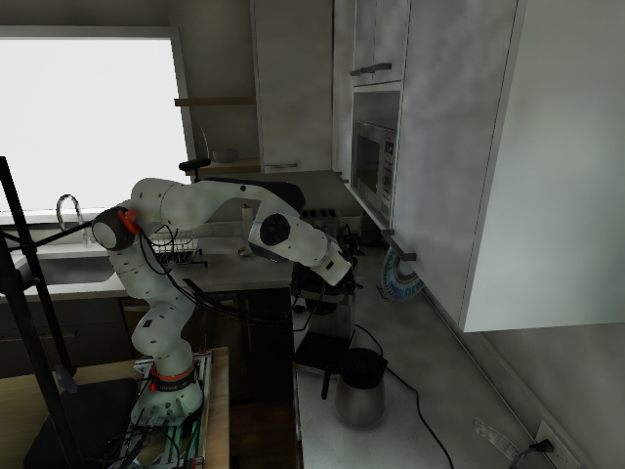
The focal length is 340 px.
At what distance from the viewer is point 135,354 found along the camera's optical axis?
1.89 meters

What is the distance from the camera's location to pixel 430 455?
91.5 centimetres

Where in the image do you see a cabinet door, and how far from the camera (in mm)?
(444, 148), 645 mm

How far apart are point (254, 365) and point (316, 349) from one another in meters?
0.89

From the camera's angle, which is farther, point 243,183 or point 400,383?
point 400,383

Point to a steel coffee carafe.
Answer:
(362,395)

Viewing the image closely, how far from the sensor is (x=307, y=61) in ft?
5.79

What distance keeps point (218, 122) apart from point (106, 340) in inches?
54.16

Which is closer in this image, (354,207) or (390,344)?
(390,344)

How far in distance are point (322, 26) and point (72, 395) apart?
1887 millimetres

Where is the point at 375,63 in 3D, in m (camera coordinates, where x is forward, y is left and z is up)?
(1.055, -0.193, 0.524)

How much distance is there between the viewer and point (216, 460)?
103.0 centimetres

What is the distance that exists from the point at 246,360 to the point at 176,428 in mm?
892

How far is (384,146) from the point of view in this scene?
1037 mm

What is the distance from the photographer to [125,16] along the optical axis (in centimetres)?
186.1

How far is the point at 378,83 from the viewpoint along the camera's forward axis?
104.1cm

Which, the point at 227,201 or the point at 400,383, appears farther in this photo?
the point at 227,201

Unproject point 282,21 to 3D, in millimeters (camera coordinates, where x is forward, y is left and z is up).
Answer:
(1689, 146, 1045)

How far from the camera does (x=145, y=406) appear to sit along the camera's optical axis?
1.09m
